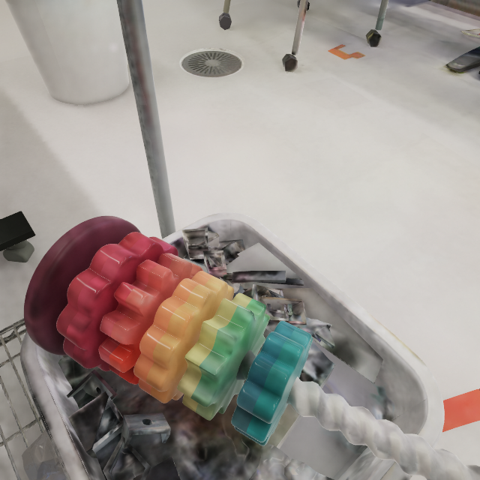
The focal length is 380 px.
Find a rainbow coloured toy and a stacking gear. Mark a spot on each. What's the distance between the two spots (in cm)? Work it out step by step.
Rainbow coloured toy: pixel (438, 464), depth ~ 27.4 cm
Stacking gear: pixel (288, 351), depth ~ 29.6 cm
Offset in the image plane ~ 12.9 cm
Depth offset = 29.6 - 27.4 = 2.2 cm
Straight-line distance = sqrt(offset in the image plane**2 + depth offset**2) = sqrt(12.9**2 + 2.2**2) = 13.1 cm
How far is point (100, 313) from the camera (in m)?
0.333
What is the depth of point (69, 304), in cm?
33.5
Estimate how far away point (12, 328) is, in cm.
56.4
